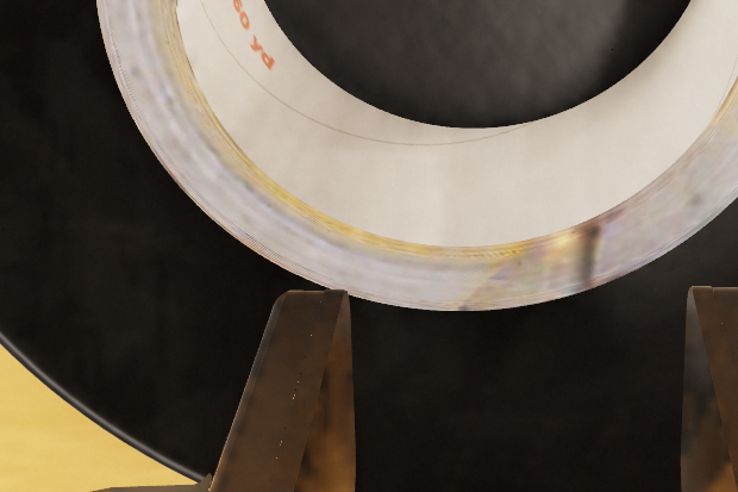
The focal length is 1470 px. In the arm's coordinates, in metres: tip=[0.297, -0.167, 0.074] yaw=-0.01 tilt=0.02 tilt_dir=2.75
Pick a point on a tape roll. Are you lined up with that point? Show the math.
Tape roll: pixel (216, 123)
Going straight down, the gripper lands at: (532, 18)
Offset right in the image ≈ -0.042 m
Offset up in the image ≈ 0.001 m
Image right, in the arm's axes = (cos(yaw), sin(yaw)) = (cos(-0.01), sin(-0.01)) = (1.000, -0.010)
Image up, in the arm's axes = (-sin(yaw), cos(yaw)) = (0.010, 1.000)
Move = offset right · image right + offset up · image up = -0.042 · (1.000, -0.010) + 0.001 · (0.010, 1.000) = (-0.042, 0.001) m
New position = tip + move = (0.297, -0.167) + (-0.042, 0.001) = (0.255, -0.166) m
Distance to move = √((-0.042)² + 0.001²) = 0.042 m
Lined up (within 0.02 m)? 0.042 ≥ 0.02, so no
